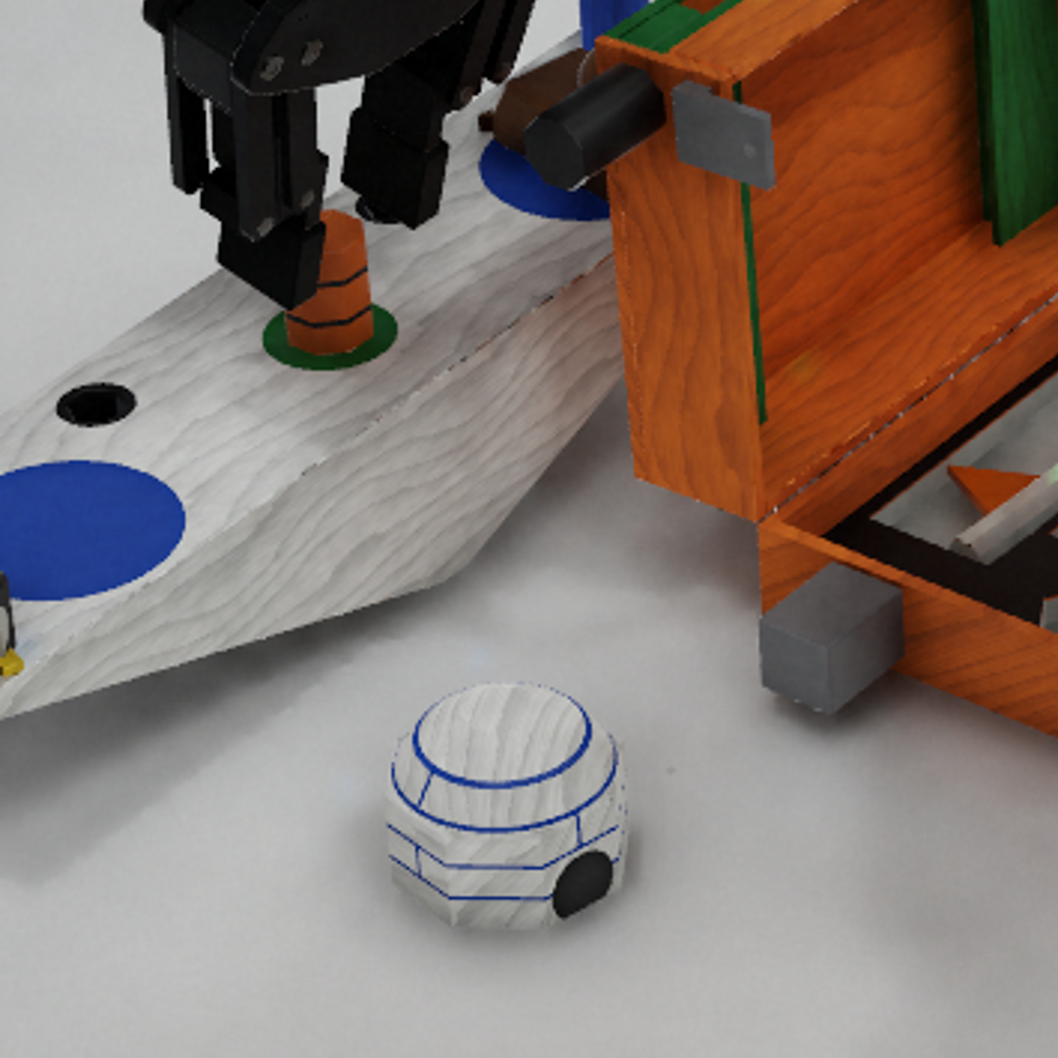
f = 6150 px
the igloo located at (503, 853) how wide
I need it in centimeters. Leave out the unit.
4.0

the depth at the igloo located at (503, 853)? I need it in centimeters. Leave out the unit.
100.0

